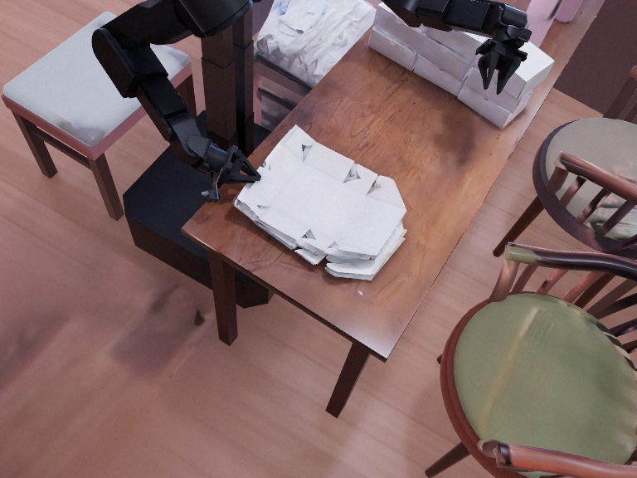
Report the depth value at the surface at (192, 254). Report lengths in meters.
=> approx. 1.98 meters
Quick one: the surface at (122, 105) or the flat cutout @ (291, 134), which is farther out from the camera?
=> the surface at (122, 105)
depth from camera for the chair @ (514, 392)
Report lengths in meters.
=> approx. 1.55 meters
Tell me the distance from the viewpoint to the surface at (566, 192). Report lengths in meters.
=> approx. 1.87 meters
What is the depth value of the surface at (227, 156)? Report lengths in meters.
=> approx. 1.40 meters
